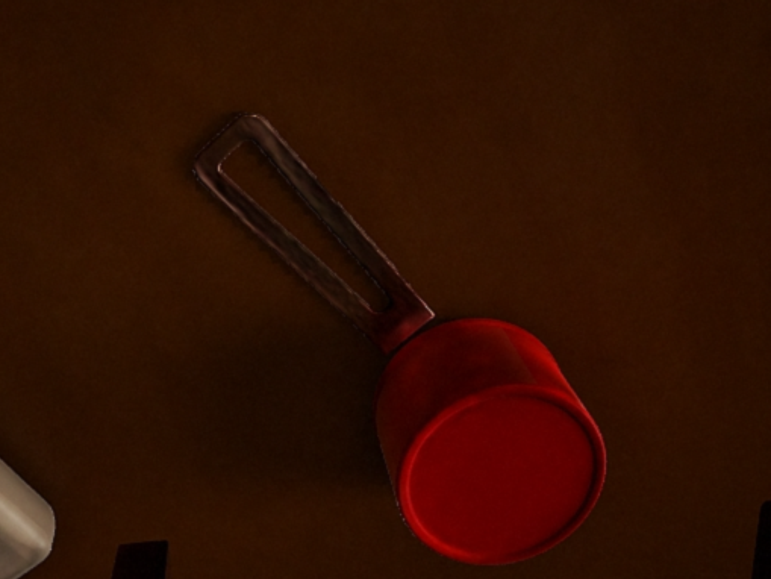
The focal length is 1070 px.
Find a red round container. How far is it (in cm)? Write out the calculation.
Position in the image: (520, 443)
Opposite edges: (414, 338), (548, 548)
Size in pixels = sqrt((548 - 414)^2 + (548 - 338)^2) = 249 px
Actual size ≈ 6.0 cm
Depth = focal length * actual size / size in pixels = 1070 * 6.0 / 249 = 25.8 cm
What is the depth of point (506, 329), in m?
0.27
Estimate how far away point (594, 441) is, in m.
0.24
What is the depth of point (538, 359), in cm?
25.5
